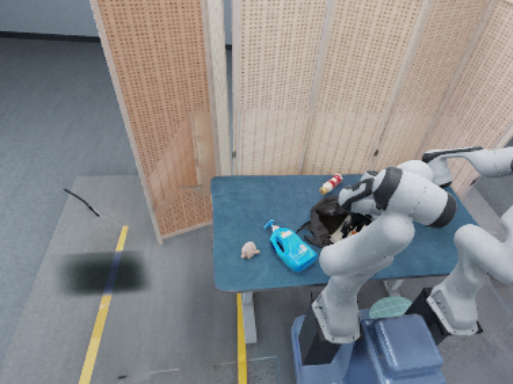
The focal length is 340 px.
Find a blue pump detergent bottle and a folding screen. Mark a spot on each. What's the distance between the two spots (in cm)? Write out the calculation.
Blue pump detergent bottle: at (304, 254), depth ≈ 147.5 cm
Folding screen: at (168, 29), depth ≈ 157.4 cm
Gap across the image ≈ 120.7 cm
Depth gap = 157.4 − 147.5 = 9.9 cm
Distance = √(gap across the image² + depth gap²) = √(120.7² + 9.9²) = 121.1 cm
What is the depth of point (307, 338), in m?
1.518
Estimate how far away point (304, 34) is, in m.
1.556
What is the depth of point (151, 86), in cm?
169.3
